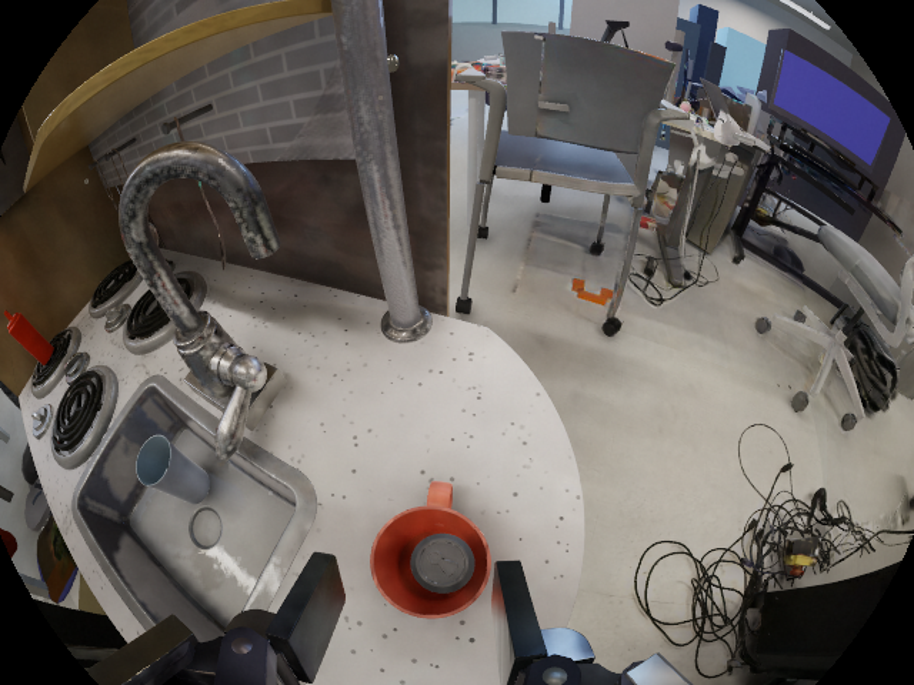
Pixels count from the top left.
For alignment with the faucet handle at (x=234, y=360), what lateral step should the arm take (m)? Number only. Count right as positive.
-0.140

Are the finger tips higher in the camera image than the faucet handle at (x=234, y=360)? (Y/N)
N

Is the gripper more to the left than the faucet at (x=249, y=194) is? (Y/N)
N

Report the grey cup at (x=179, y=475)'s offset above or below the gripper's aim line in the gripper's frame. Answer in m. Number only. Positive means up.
-0.050

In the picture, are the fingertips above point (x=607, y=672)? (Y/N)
Y

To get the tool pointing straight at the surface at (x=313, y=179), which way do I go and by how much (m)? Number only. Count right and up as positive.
[-0.100, +0.189]

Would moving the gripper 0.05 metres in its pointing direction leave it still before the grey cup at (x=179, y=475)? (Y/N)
Y

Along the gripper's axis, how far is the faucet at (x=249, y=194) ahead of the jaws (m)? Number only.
0.060

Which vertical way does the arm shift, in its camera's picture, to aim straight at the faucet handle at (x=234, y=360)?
up

